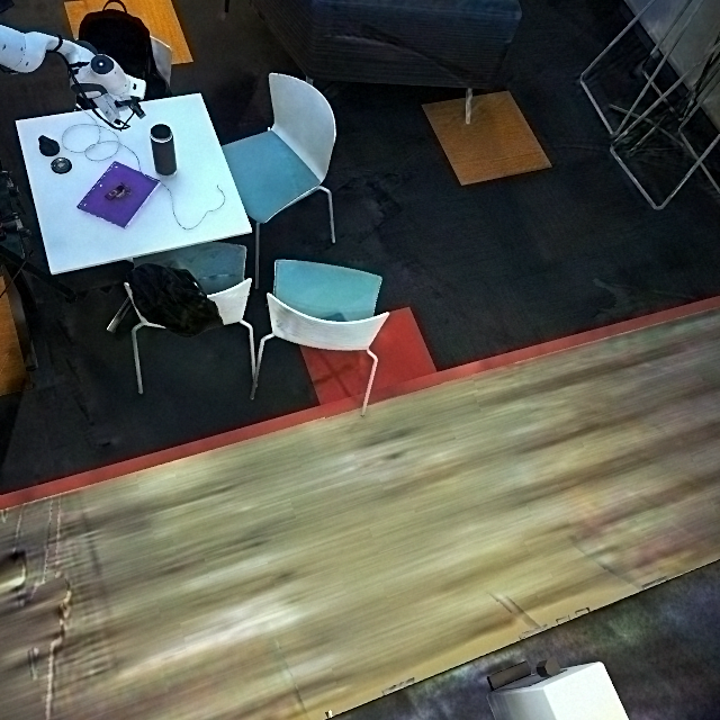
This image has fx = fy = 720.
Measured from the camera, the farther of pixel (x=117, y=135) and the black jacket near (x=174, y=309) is pixel (x=117, y=135).
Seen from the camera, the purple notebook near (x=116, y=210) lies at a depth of 2.76 m.
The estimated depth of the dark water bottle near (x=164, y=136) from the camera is 2.78 m.
